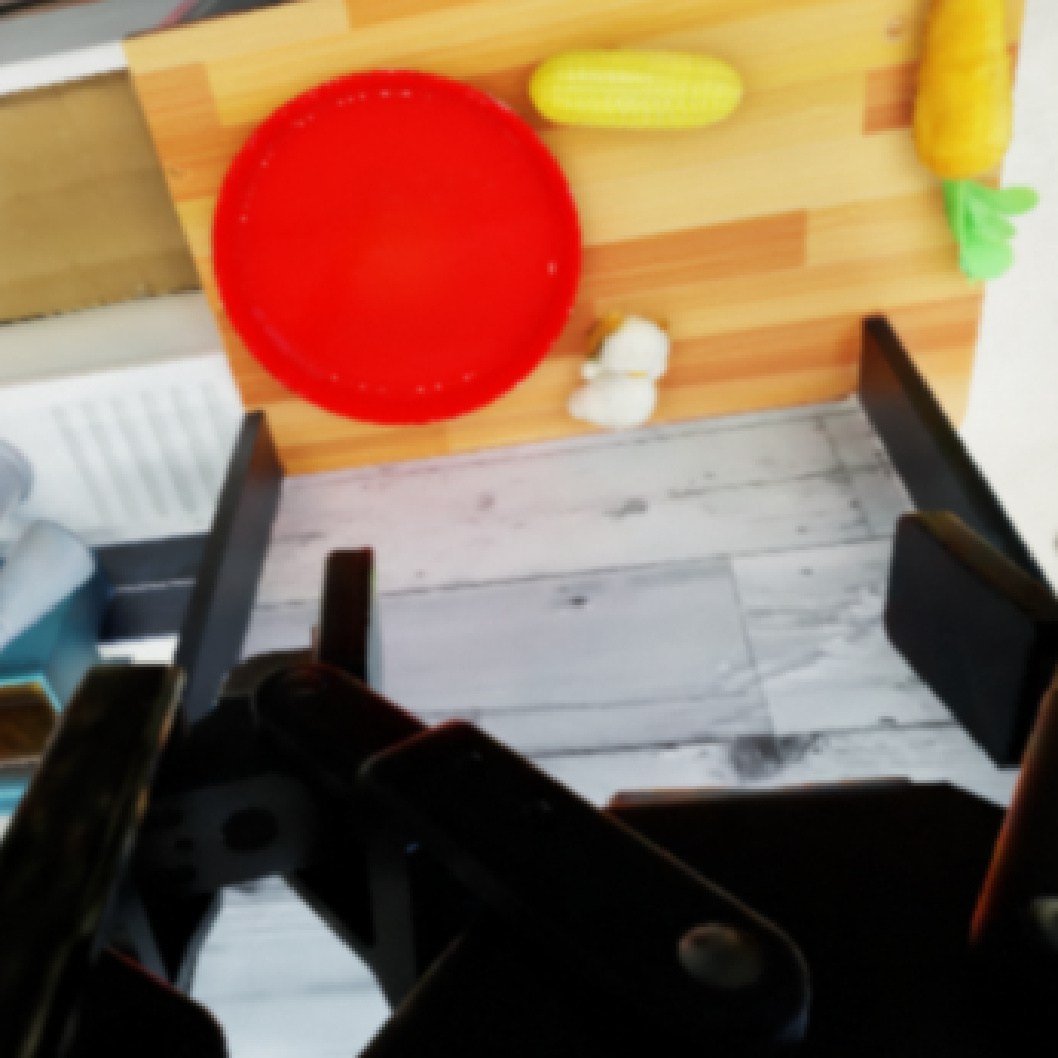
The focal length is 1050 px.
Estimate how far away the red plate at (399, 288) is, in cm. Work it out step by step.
Actual span ≈ 18.4 cm
Edge pixels: (210, 247), (580, 247)
Span in the image = 580 - 210 = 370 px
Depth = focal length · actual span / span in the image = 1050 · 18.4 / 370 = 52.2 cm
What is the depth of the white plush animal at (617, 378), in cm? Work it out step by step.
Actual span ≈ 5.9 cm
Edge pixels: (602, 427), (636, 318)
Span in the image = √((636 - 602)² + (427 - 318)²) = 114 px
Depth = focal length · actual span / span in the image = 1050 · 5.9 / 114 = 54.3 cm
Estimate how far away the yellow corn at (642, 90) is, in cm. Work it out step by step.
Actual span ≈ 9.3 cm
Edge pixels: (529, 90), (742, 90)
Span in the image = 742 - 529 = 213 px
Depth = focal length · actual span / span in the image = 1050 · 9.3 / 213 = 45.8 cm
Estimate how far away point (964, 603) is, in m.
0.140
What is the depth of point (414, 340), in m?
0.562
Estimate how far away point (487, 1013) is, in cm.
7.9
